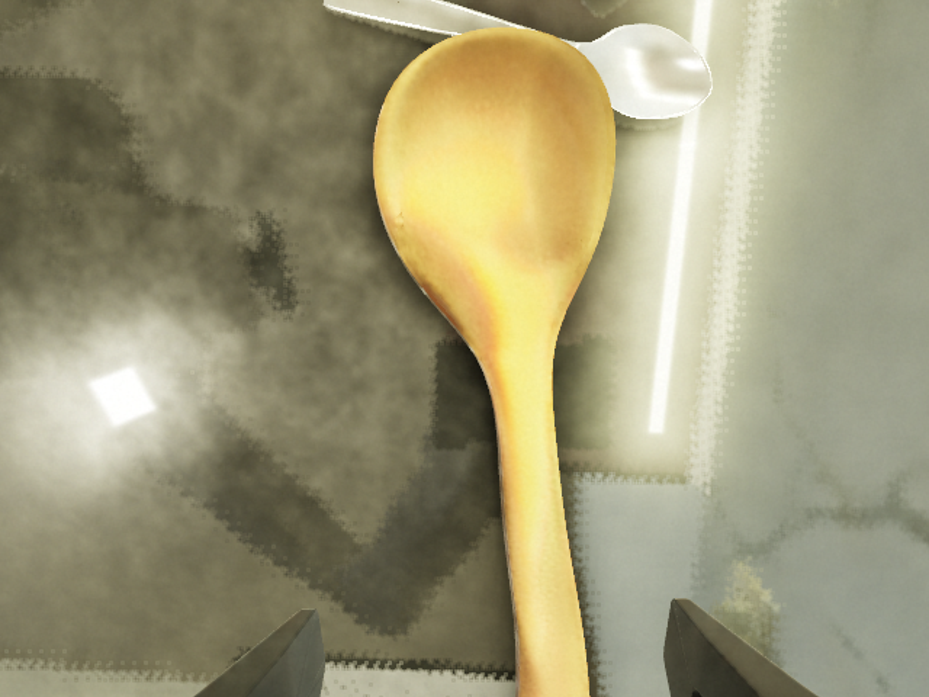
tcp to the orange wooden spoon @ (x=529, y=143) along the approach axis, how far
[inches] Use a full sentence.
Along the gripper's pointing direction, the orange wooden spoon @ (x=529, y=143) lies ahead of the fingertips by 4.1 in.
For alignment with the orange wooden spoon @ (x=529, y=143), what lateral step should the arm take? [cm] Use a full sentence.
Compared with the fingertips, the orange wooden spoon @ (x=529, y=143) sits off to the side by 1.0 cm right.
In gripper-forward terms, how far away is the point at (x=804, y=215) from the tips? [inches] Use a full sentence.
The forward offset of the point at (x=804, y=215) from the gripper's fingertips along the tool axis is 4.3 in.
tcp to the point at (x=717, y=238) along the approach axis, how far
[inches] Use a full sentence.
Along the tool axis, the point at (x=717, y=238) sits beyond the tool tip by 4.3 in.
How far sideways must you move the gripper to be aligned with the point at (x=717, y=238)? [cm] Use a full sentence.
Relative to the jaws, the side-to-side position of the point at (x=717, y=238) is 6.9 cm right.
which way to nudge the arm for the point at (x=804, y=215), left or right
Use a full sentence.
Aligning the TCP with the point at (x=804, y=215) requires a shift to the right.
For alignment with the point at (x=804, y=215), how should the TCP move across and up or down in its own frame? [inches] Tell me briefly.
You'd move 3.7 in right and 2.3 in up.
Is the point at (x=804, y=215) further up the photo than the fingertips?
Yes.
